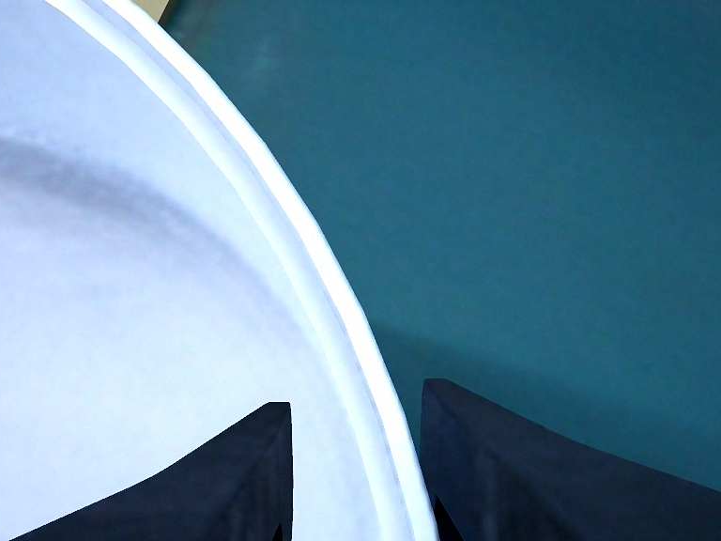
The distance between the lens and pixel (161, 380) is 13.6cm.
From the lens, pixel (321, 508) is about 12.9cm away.
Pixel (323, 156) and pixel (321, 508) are 9.6cm apart.
